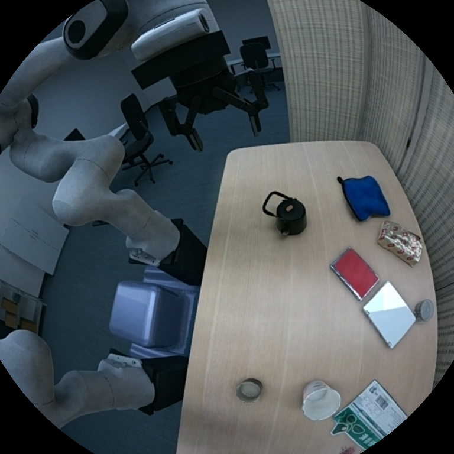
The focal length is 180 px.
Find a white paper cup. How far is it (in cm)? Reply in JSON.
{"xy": [318, 399], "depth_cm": 23.2}
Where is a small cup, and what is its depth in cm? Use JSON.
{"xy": [251, 389], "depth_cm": 29.6}
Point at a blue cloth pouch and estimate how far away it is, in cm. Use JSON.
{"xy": [366, 193], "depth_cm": 43.6}
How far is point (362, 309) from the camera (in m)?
0.32
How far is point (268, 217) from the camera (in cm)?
53.6
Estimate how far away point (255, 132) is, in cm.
24.2
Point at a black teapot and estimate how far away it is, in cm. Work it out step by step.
Pixel: (290, 227)
Edges: (268, 194), (304, 230)
Size in the image = sqrt((304 - 268)^2 + (230 - 194)^2) = 51 px
Real size ≈ 13.8 cm
Distance = focal length * real size / size in the image = 180 * 13.8 / 51 = 48.7 cm
